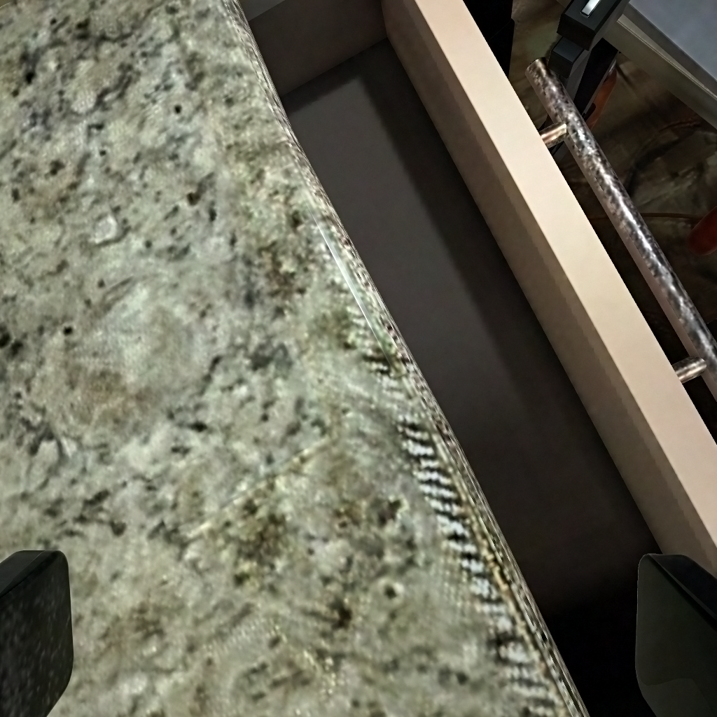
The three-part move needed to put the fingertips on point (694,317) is 15 cm to the right, 4 cm up and 16 cm forward.
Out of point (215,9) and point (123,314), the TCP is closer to point (123,314).
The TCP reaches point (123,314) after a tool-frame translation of 9 cm to the left, 4 cm up and 12 cm forward.
